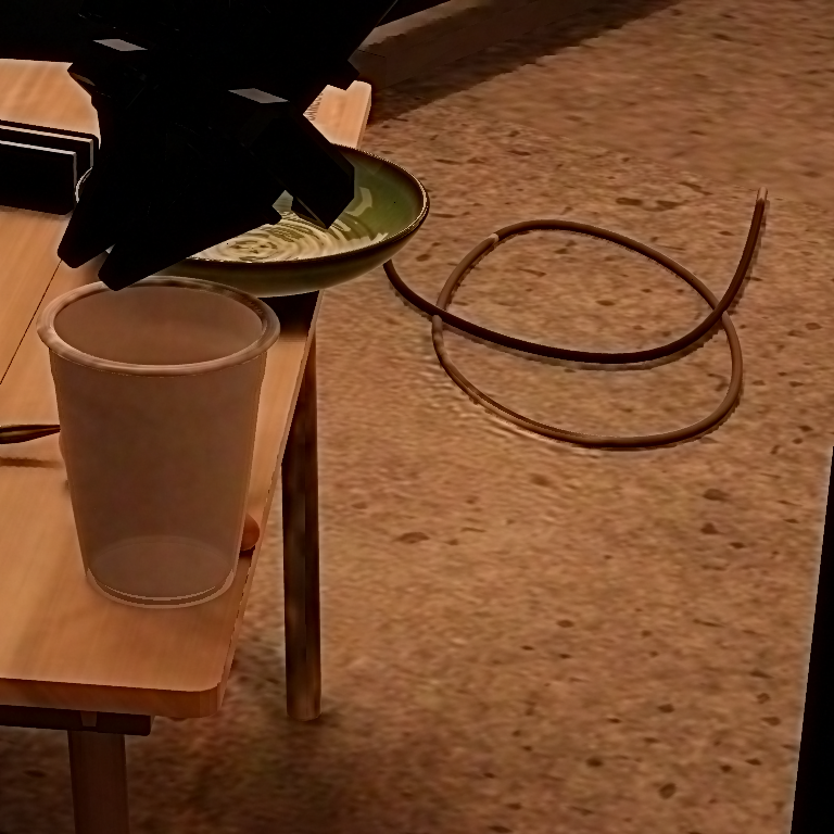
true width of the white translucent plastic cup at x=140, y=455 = 0.3 feet
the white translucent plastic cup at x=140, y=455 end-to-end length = 0.5 feet
